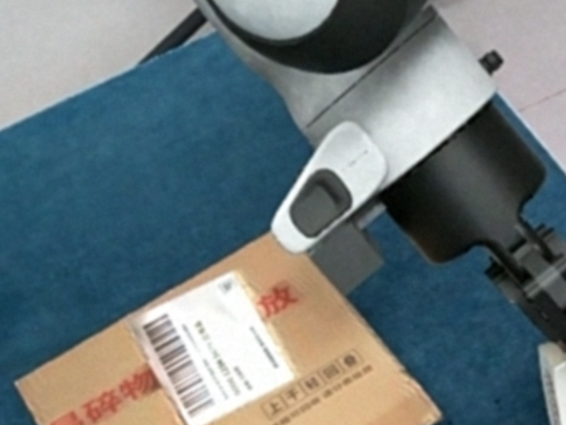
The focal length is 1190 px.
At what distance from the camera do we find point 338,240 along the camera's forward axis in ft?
1.816

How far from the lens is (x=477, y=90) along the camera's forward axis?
56.0 cm

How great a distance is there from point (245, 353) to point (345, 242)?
19.2cm

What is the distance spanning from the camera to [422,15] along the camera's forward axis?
562 mm

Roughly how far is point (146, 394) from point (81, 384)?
0.147 feet

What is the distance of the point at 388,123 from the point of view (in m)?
0.551

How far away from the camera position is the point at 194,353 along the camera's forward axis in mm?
733

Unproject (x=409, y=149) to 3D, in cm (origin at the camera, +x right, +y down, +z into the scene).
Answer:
(5.8, -2.9, 55.1)

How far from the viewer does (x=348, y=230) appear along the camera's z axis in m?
0.553

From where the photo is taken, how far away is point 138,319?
0.762 m

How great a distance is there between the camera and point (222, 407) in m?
0.703

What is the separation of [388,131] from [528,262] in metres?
0.089

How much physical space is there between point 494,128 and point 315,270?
0.220 meters

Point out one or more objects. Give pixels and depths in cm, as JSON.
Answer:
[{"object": "brown cardboard box", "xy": [268, 407], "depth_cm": 69.6}]

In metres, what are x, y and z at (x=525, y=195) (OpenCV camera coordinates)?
(0.114, -0.008, 0.560)
